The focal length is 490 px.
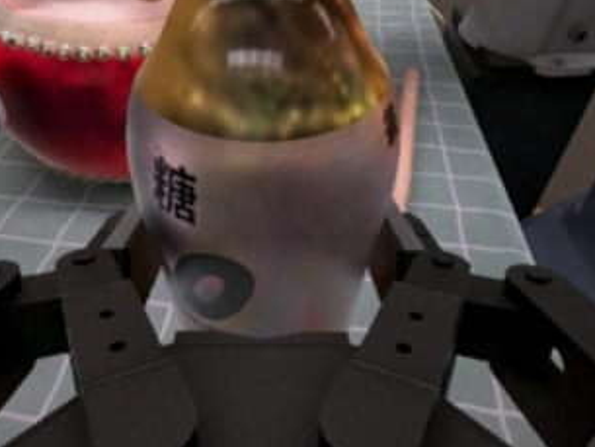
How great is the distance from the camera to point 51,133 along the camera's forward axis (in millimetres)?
324

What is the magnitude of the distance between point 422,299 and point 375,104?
0.123 feet

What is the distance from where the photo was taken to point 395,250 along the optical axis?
121 mm

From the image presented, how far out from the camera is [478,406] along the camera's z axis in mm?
279

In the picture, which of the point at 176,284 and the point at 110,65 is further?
the point at 110,65

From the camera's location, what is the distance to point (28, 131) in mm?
331

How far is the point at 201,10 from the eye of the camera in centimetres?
8.2

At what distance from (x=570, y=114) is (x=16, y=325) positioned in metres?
0.625

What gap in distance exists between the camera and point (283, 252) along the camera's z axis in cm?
9.9

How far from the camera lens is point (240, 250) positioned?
0.098 metres

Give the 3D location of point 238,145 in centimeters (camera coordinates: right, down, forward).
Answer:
(-1.1, -1.4, 8.5)

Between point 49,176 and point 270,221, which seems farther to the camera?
point 49,176

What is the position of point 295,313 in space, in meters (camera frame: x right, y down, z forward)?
(-0.001, 0.021, 0.119)

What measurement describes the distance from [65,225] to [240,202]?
0.306m

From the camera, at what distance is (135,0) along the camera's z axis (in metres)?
0.324

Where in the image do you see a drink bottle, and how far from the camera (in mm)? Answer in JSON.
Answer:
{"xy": [268, 86], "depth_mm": 83}

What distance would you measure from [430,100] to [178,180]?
452 millimetres
